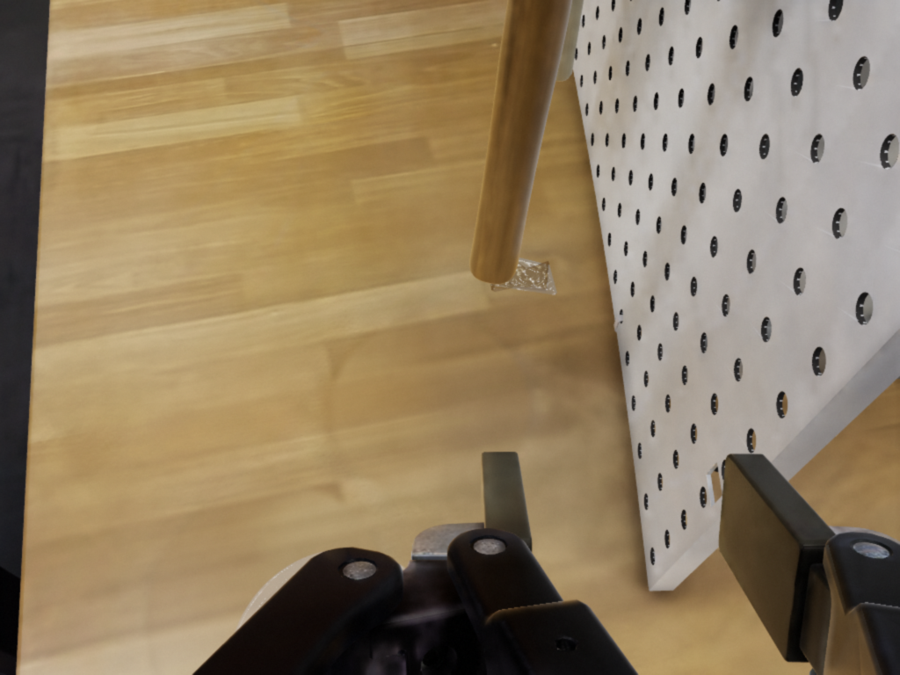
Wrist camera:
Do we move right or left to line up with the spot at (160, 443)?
left

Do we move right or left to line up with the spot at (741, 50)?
right

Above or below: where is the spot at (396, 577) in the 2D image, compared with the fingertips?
below

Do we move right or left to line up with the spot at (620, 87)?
right

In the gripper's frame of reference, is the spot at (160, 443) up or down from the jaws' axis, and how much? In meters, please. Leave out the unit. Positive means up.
-0.081

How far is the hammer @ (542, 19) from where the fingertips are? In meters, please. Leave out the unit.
0.154

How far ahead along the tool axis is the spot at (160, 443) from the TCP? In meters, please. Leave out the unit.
0.224

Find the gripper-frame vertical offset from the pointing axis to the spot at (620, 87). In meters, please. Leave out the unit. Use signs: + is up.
0.092

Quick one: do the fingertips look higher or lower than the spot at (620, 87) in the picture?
lower

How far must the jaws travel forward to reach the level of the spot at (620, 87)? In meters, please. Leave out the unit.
0.298

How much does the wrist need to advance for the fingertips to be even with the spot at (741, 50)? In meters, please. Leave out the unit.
0.134

